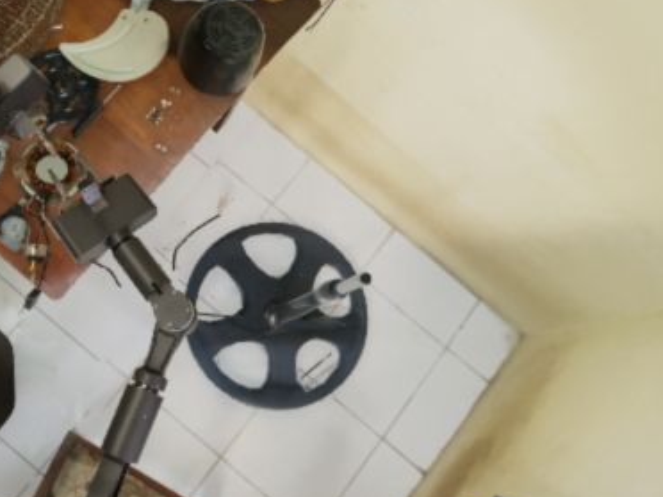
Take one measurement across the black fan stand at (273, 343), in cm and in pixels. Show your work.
Physical span: about 48.5 cm
Endpoints: (267, 411), (284, 222)
Span in pixels = sqrt((284 - 267)^2 + (411 - 222)^2) = 190 px
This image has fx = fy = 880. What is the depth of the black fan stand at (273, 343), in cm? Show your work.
Depth = focal length * physical span / span in pixels = 880 * 48.5 / 190 = 224.6 cm
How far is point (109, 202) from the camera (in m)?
1.343
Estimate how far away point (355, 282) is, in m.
1.562
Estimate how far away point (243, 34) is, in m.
1.503
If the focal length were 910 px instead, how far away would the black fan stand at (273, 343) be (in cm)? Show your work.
Depth = focal length * physical span / span in pixels = 910 * 48.5 / 190 = 232.3 cm
